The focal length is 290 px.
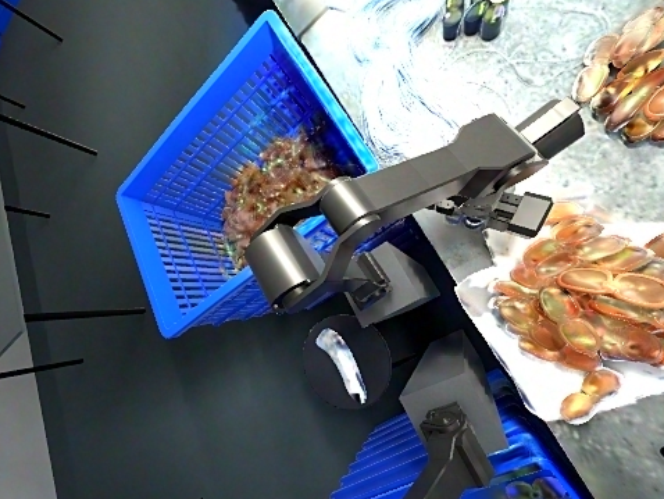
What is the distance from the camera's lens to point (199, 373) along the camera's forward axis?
173.2 centimetres

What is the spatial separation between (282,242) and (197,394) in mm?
1933

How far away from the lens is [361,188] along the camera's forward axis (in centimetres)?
24.9

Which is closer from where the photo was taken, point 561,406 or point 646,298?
point 646,298

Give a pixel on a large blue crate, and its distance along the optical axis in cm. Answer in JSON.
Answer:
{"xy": [188, 124], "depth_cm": 80.2}

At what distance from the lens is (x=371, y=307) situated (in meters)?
0.632

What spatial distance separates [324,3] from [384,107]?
1.167 ft

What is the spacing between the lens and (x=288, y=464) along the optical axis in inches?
55.58

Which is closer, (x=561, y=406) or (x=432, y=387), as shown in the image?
(x=561, y=406)

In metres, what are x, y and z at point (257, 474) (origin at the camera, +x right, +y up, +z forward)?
(-0.434, -1.289, 1.471)

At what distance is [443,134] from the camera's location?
2.060 ft

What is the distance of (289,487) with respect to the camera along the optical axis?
1391 mm

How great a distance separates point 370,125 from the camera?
678 millimetres

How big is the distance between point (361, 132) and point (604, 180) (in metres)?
0.445

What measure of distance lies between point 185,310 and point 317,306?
30.51 inches

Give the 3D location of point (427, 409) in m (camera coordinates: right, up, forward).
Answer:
(0.184, -0.325, 0.559)

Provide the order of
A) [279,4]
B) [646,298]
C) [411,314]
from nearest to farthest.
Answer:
[646,298], [279,4], [411,314]

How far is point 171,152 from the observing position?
84.0 centimetres
